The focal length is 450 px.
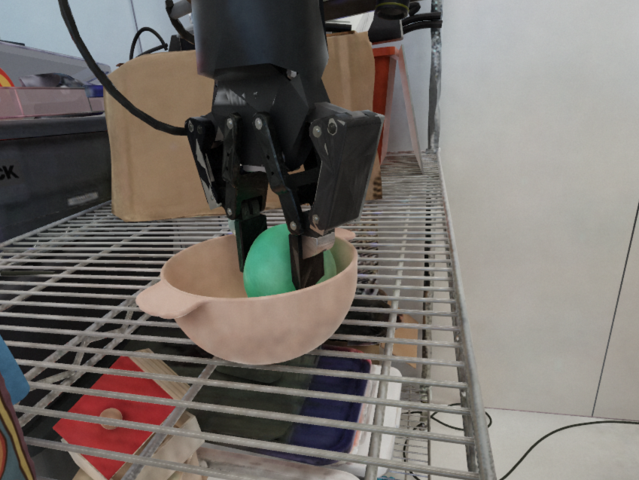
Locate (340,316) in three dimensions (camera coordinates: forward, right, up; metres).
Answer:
(0.250, 0.011, -0.043)

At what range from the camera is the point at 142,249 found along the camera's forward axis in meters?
0.49

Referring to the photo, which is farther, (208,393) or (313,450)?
(208,393)

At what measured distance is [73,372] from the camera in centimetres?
29.7

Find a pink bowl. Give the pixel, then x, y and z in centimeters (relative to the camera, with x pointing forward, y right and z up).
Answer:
(208, 316), at (22.3, -5.7, -3.9)

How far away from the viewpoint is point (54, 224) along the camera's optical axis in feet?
2.03

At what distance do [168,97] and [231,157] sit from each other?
0.39 meters

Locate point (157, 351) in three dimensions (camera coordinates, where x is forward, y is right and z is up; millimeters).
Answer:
(900, -340, -235)

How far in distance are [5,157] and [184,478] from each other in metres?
0.57

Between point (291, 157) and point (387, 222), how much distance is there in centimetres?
29.4

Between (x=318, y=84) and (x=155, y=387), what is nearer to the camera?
(x=318, y=84)

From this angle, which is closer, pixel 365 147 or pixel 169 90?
pixel 365 147

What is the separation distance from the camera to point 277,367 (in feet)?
0.83

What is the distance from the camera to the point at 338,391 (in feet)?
2.56

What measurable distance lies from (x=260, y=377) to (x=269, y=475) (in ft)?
0.56

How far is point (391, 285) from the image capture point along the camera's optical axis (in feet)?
1.16

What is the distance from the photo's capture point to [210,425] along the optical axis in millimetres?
681

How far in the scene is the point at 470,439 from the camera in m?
0.20
